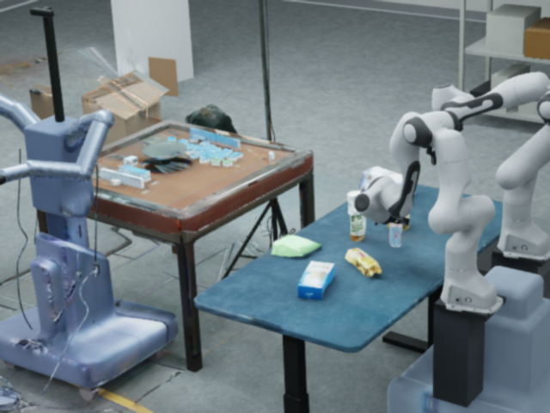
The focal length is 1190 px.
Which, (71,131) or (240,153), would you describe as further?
(240,153)

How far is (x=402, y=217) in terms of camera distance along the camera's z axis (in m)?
4.458

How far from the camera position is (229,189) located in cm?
540.6

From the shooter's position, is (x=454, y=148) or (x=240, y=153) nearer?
(x=454, y=148)

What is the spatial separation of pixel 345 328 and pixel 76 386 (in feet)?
5.592

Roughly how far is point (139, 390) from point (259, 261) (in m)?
1.024

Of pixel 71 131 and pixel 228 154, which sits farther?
pixel 228 154

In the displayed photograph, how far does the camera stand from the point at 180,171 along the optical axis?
225.48 inches

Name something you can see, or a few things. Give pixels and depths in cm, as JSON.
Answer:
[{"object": "long white block", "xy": [132, 180], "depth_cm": 555.9}, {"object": "bottle", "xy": [357, 232], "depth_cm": 481.8}, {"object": "light green pouch", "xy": [280, 245], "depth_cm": 473.1}, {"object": "yellow snack packet", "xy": [366, 262], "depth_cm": 453.4}]

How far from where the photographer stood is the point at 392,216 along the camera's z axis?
4.458 metres

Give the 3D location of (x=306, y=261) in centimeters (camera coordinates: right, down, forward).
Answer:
(12.4, 21.9, 468.2)

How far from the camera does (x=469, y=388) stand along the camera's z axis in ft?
14.310

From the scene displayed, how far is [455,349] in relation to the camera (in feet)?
14.149

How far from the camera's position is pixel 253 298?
440.9 cm

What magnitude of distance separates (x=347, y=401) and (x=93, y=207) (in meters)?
1.463

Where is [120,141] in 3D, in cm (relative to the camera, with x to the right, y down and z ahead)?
(-79.1, -33.3, 607.7)

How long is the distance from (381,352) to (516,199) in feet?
4.210

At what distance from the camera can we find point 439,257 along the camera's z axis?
4665 millimetres
